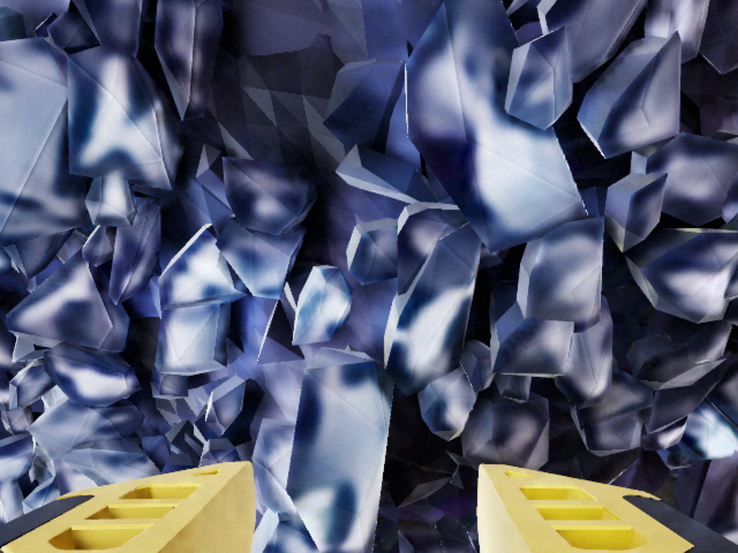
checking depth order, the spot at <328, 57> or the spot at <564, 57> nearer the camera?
the spot at <564, 57>
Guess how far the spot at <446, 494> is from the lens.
around 16.2 cm
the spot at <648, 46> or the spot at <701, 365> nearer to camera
the spot at <648, 46>
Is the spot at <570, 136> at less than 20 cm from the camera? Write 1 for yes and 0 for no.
1
